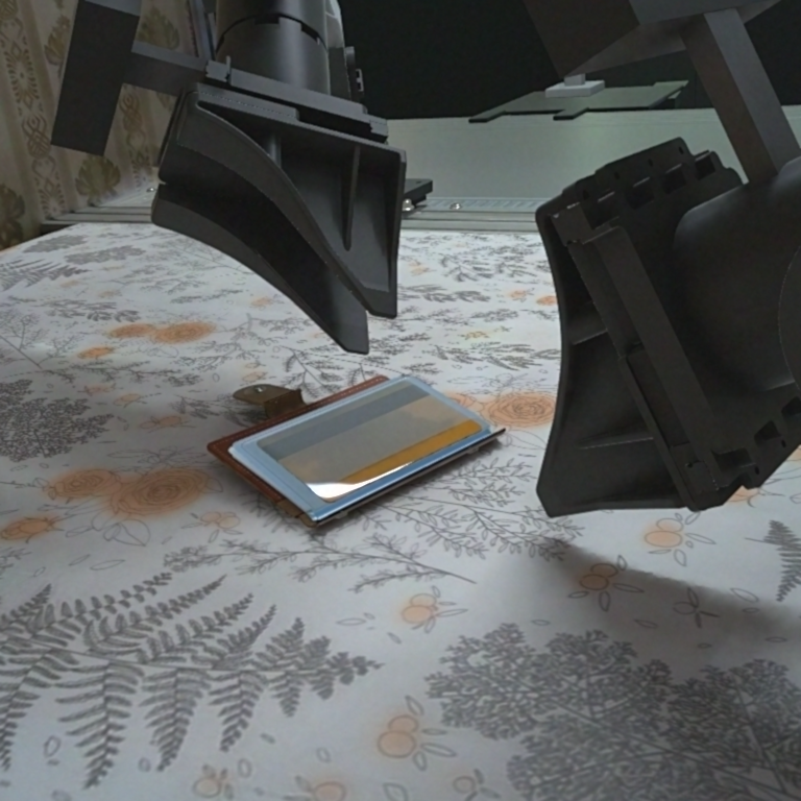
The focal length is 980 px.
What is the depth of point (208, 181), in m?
0.461
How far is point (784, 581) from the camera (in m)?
0.322
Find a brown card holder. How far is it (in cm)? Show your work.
Location: (269, 463)
Endpoints: (220, 460), (489, 442)
Size in pixels = √((489 − 220)² + (460 − 442)²) = 270 px
True size ≈ 11.8 cm
Distance = focal length × true size ÷ size in pixels = 980 × 11.8 ÷ 270 = 42.8 cm
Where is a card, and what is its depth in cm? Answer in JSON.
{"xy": [352, 487], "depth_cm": 39.2}
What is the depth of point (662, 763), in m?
0.256
